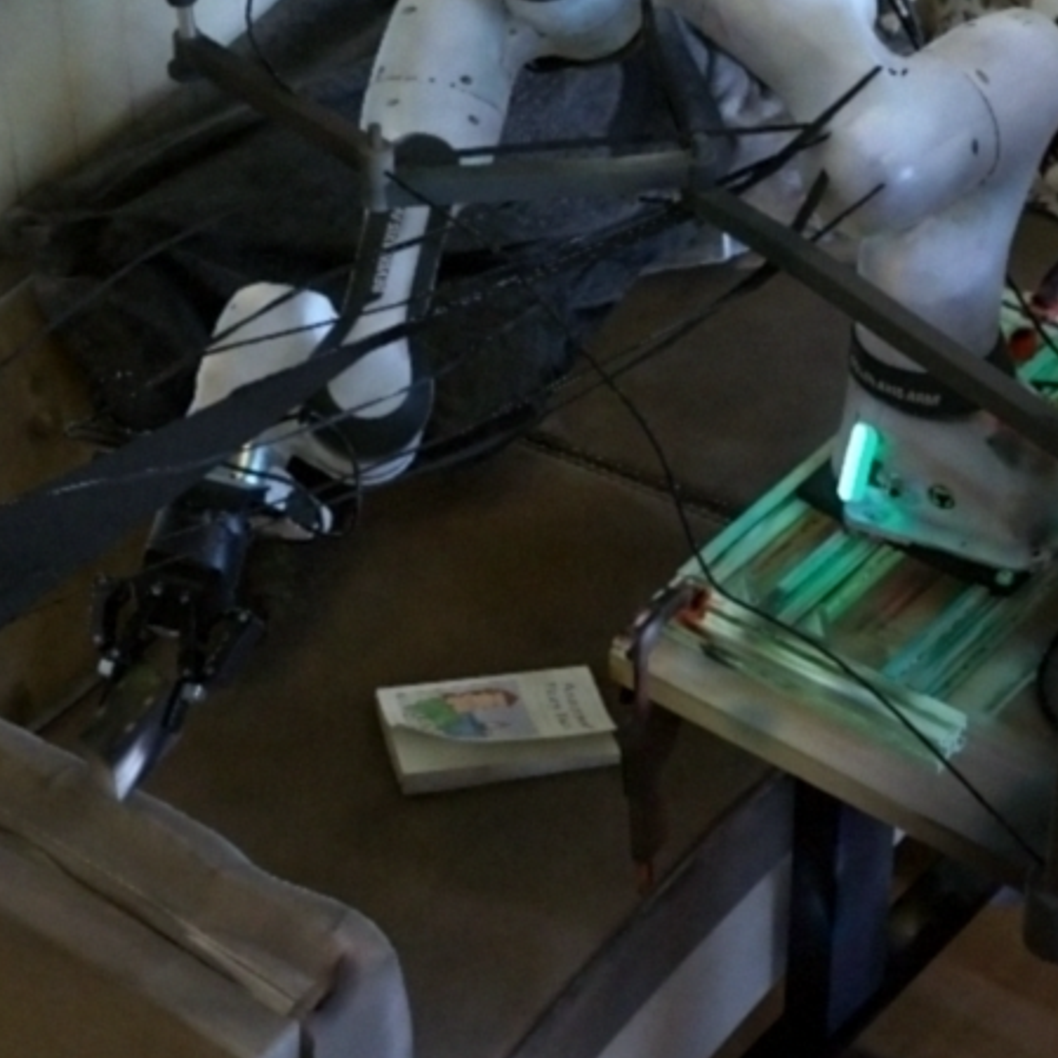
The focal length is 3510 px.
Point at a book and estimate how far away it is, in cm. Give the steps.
Position in the image: (505, 712)
Opposite edges: (386, 742), (609, 717)
Span in the image = √((609 − 386)² + (742 − 717)²) = 224 px
True span ≈ 20.0 cm
Distance from the camera = focal length × true span ÷ span in the image = 3510 × 20.0 ÷ 224 = 313.4 cm
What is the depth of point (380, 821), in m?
3.038
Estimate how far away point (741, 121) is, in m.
3.648
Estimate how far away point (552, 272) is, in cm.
254.3
